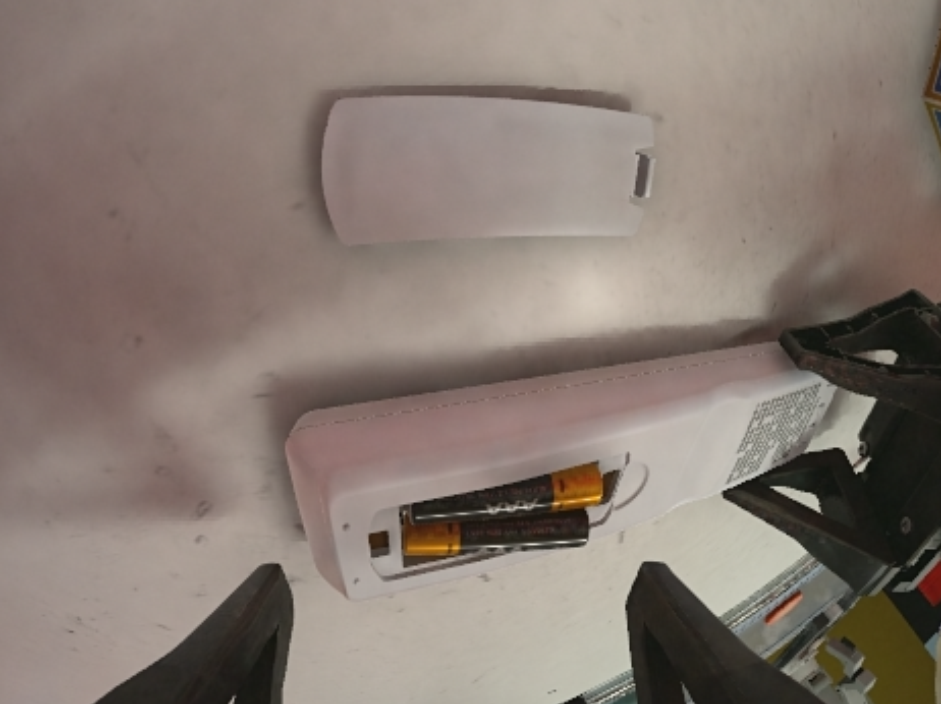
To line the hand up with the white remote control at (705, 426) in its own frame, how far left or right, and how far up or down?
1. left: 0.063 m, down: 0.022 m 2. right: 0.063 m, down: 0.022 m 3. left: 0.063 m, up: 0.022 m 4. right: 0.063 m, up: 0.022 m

4.

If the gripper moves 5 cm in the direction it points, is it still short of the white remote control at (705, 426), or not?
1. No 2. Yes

1.

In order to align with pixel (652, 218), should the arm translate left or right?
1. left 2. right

2.

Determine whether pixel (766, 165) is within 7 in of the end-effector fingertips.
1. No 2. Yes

2.

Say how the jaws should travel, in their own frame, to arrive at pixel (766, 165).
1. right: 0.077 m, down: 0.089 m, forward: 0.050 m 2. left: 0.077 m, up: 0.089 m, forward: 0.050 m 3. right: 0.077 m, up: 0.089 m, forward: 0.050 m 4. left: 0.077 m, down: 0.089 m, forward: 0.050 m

3.

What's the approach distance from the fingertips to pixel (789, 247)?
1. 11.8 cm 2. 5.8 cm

2.

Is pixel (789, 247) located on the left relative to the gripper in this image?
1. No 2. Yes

1.

